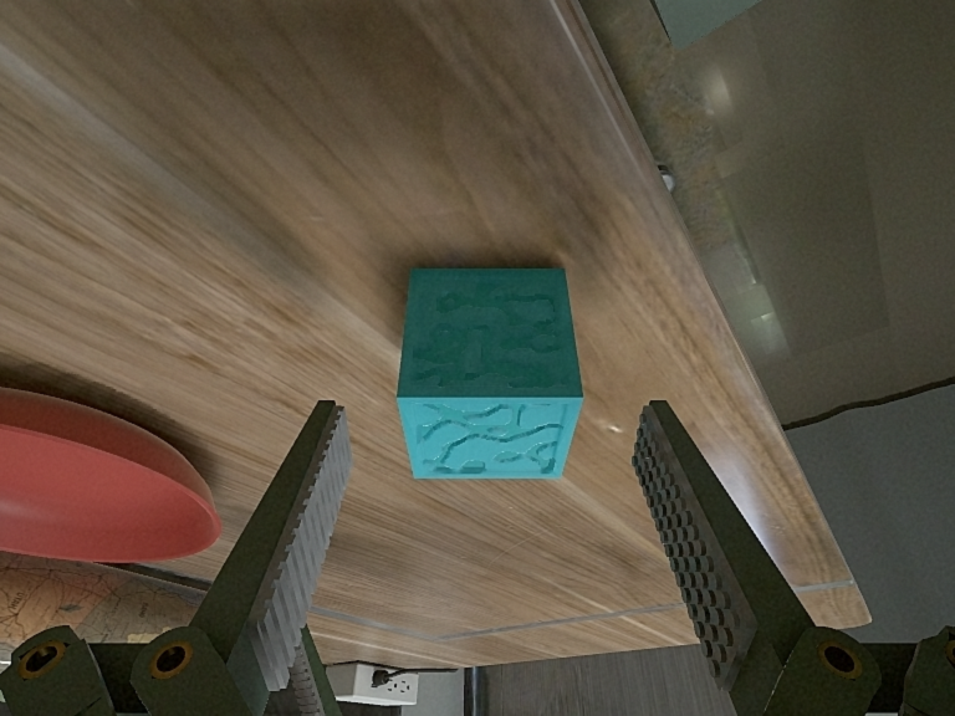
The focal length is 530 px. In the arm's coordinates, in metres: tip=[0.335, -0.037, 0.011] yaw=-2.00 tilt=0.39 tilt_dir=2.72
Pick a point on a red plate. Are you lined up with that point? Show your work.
Red plate: pixel (57, 507)
Spot straight below the gripper: (489, 321)
Offset right in the image ≈ -0.252 m
Offset up in the image ≈ -0.161 m
Image right, in the arm's axes = (cos(yaw), sin(yaw)) = (cos(-2.00), sin(-2.00)) = (-0.416, -0.909)
Image up, in the arm's axes = (-sin(yaw), cos(yaw)) = (0.909, -0.416)
Move = offset right × image right + offset up × image up = -0.252 × (-0.416, -0.909) + (-0.161) × (0.909, -0.416) = (-0.042, 0.296) m
New position = tip + move = (0.335, -0.037) + (-0.042, 0.296) = (0.293, 0.259) m
Distance to move = √((-0.042)² + 0.296²) = 0.299 m
Lined up (within 0.02 m)? 0.299 ≥ 0.02, so no
